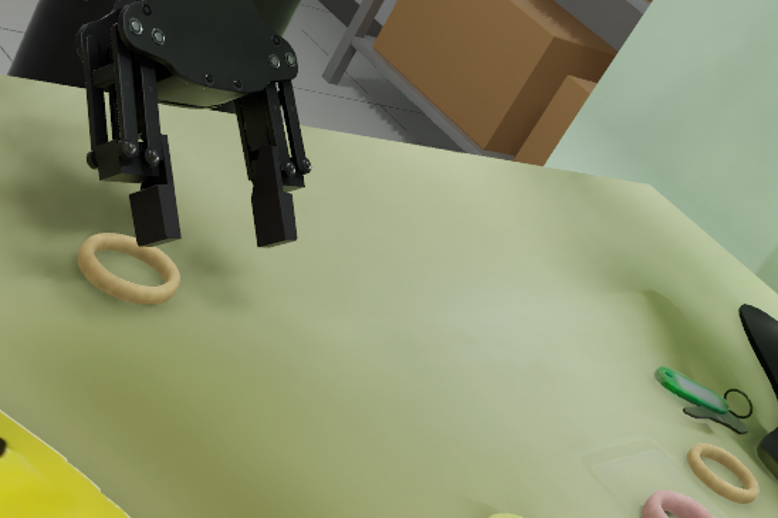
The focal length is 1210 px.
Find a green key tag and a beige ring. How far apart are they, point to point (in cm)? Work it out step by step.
Green key tag: at (689, 386), depth ≈ 67.1 cm
Beige ring: at (84, 259), depth ≈ 44.9 cm
Difference in the image plane ≈ 27.7 cm
Depth difference = 67.1 − 44.9 = 22.2 cm
Total distance = √(difference in the image plane² + depth difference²) = √(27.7² + 22.2²) = 35.5 cm
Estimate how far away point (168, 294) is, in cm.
46.1
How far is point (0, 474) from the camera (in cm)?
32.9
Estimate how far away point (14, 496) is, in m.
0.33
